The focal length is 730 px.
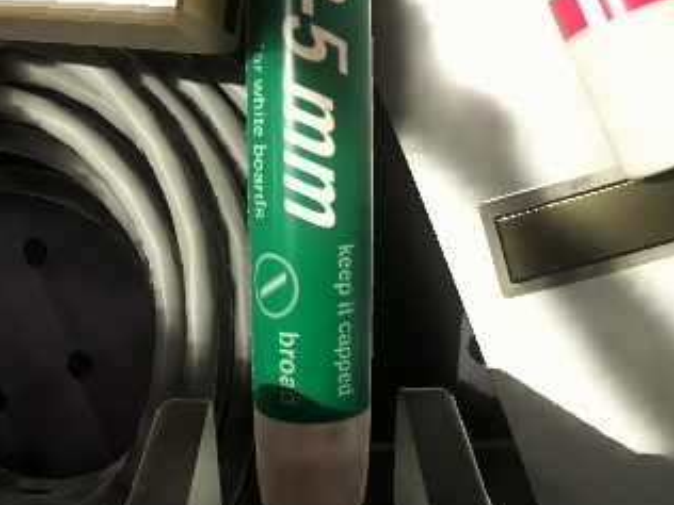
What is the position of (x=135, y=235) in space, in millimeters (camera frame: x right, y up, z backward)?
(-34, 3, -120)

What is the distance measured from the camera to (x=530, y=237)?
94mm

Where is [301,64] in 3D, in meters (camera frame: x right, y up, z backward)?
(-0.004, 0.023, -0.089)

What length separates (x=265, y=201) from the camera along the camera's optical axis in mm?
94

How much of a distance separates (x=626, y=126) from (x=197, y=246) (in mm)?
68

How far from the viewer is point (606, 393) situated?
9.6 centimetres

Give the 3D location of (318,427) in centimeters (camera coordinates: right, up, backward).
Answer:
(-0.2, -2.4, -9.8)

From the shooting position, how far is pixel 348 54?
0.09 m

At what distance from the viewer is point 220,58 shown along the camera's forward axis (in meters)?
0.13

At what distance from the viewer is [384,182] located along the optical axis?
12.8 cm

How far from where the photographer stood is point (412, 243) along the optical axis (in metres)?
0.13

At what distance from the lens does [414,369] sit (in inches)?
5.07

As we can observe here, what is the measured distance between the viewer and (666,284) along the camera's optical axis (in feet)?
0.30
